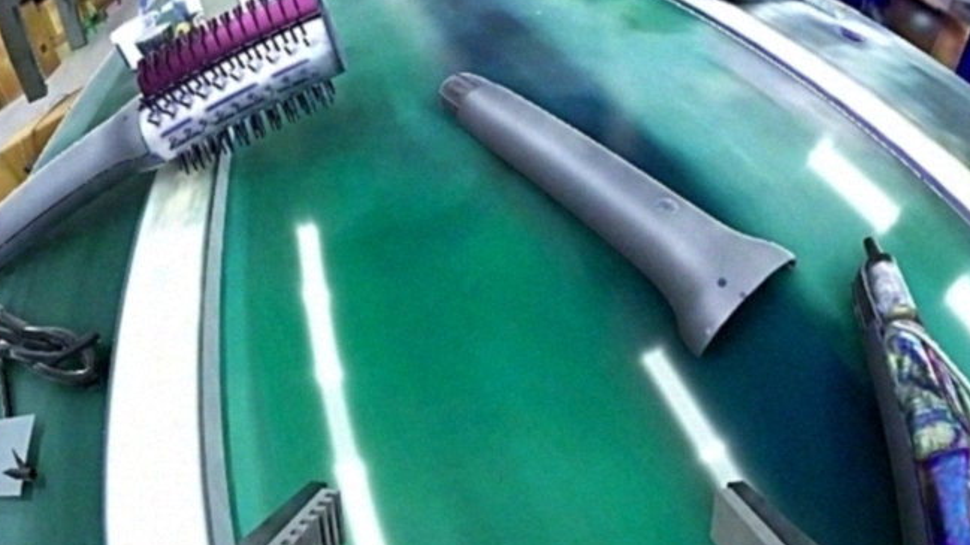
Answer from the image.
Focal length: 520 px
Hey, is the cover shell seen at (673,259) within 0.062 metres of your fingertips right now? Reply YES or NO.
NO

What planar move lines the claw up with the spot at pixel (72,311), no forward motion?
Left: 0.264 metres and up: 0.028 metres

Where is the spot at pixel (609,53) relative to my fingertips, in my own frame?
Right: 0.063 metres, up: 0.219 metres and forward: 0.276 metres

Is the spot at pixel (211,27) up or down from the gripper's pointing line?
Up

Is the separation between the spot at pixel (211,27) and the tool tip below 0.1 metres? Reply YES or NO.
NO

